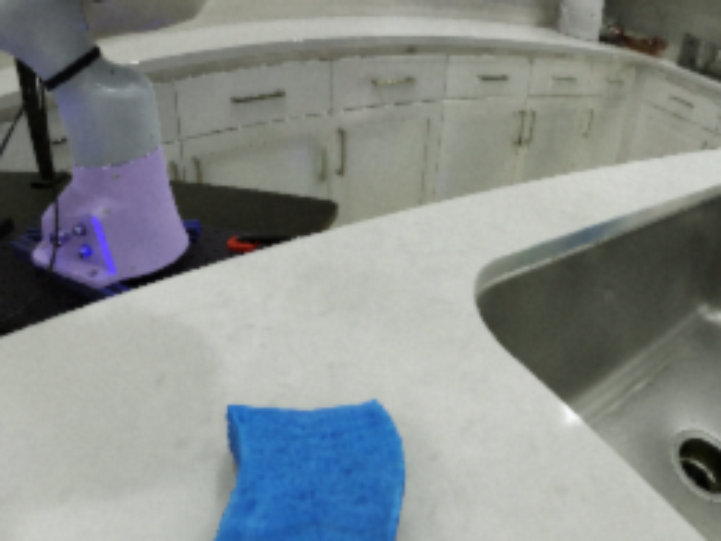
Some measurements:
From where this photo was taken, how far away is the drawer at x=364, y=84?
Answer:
about 162 cm
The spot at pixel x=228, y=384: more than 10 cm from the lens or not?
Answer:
yes
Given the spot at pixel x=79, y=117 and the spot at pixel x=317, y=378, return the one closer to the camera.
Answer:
the spot at pixel x=317, y=378
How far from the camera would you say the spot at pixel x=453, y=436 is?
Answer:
about 24 cm
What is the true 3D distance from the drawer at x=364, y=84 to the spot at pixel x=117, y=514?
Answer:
about 160 cm
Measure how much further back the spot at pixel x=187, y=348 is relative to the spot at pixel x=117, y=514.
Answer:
about 9 cm
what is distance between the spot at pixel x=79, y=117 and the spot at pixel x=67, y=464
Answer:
about 43 cm
